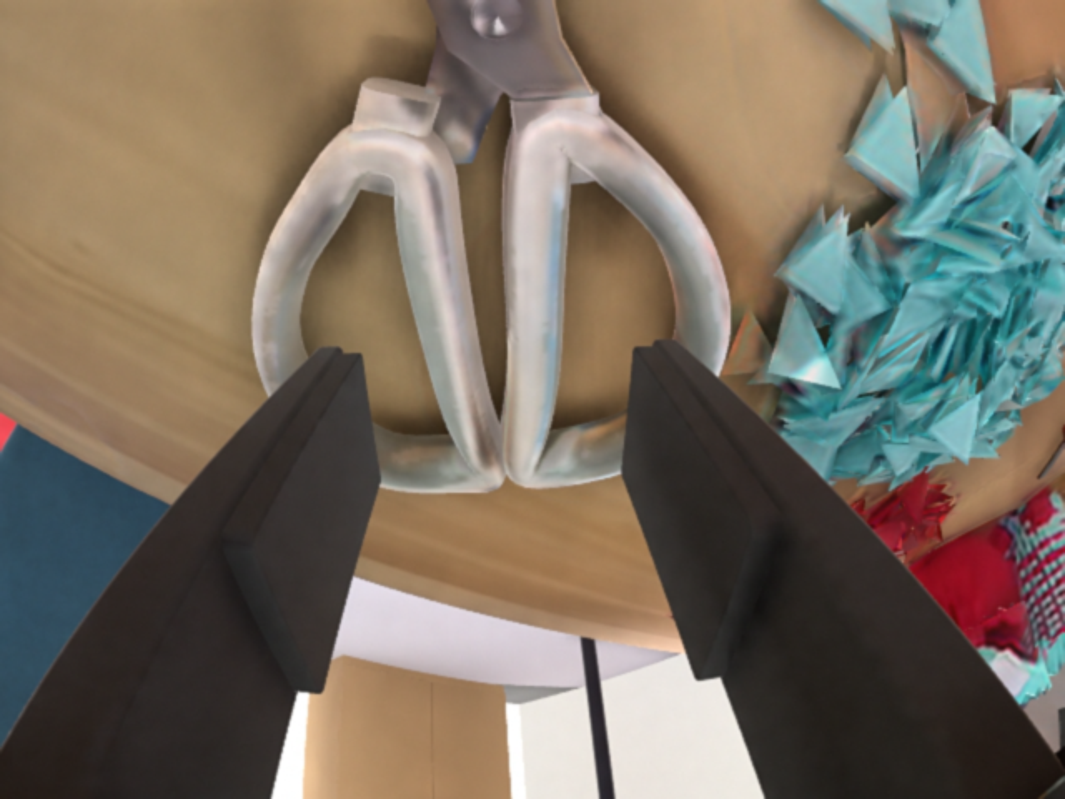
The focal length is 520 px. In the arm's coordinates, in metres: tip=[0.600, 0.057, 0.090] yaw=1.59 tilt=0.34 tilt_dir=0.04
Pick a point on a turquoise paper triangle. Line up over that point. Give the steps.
Turquoise paper triangle: pixel (1027, 110)
Where the gripper would land: (495, 300)
Offset right in the picture ≈ 0.113 m
Offset up in the picture ≈ 0.060 m
Picture right, in the arm's axes = (cos(yaw), sin(yaw)) = (cos(1.59), sin(1.59)) = (-0.019, 1.000)
Picture up, in the arm's axes = (-sin(yaw), cos(yaw)) = (-1.000, -0.019)
Move = offset right × picture right + offset up × picture up = 0.113 × (-0.019, 1.000) + 0.060 × (-1.000, -0.019) = (-0.062, 0.112) m
New position = tip + move = (0.600, 0.057) + (-0.062, 0.112) = (0.538, 0.169) m
Length of the move = √((-0.062)² + 0.112²) = 0.128 m
Lined up before the move (within 0.02 m)? 0.128 ≥ 0.02, so no
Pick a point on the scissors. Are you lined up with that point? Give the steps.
Scissors: pixel (435, 132)
Where the gripper would land: (495, 300)
Offset right in the picture ≈ -0.008 m
Offset up in the picture ≈ 0.035 m
Picture right, in the arm's axes = (cos(yaw), sin(yaw)) = (cos(1.59), sin(1.59)) = (-0.019, 1.000)
Picture up, in the arm's axes = (-sin(yaw), cos(yaw)) = (-1.000, -0.019)
Move = offset right × picture right + offset up × picture up = -0.008 × (-0.019, 1.000) + 0.035 × (-1.000, -0.019) = (-0.035, -0.009) m
New position = tip + move = (0.600, 0.057) + (-0.035, -0.009) = (0.565, 0.048) m
Length of the move = √((-0.035)² + (-0.009)²) = 0.036 m
Lined up (within 0.02 m)? 0.036 ≥ 0.02, so no
